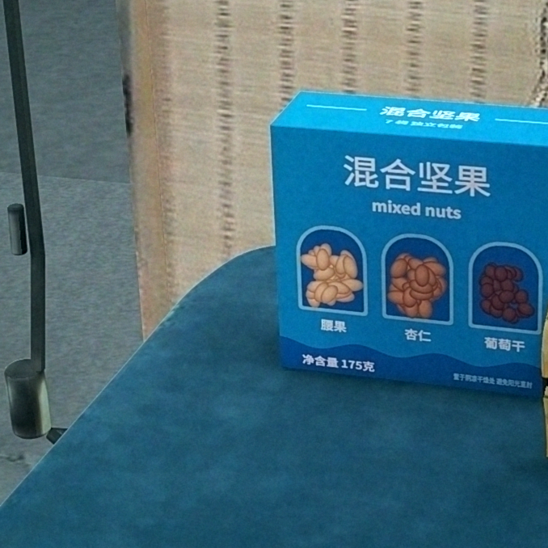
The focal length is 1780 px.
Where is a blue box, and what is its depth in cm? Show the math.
Location: (435, 208)
Opposite edges: (412, 382), (432, 100)
Size in the image = √((432 − 412)² + (382 − 100)²) = 283 px
Physical size ≈ 14.9 cm
Distance from the camera = focal length × physical size / size in the image = 1780 × 14.9 / 283 = 93.7 cm
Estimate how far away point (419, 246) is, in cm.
91.1
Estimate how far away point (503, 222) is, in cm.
89.2
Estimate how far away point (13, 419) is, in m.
2.20
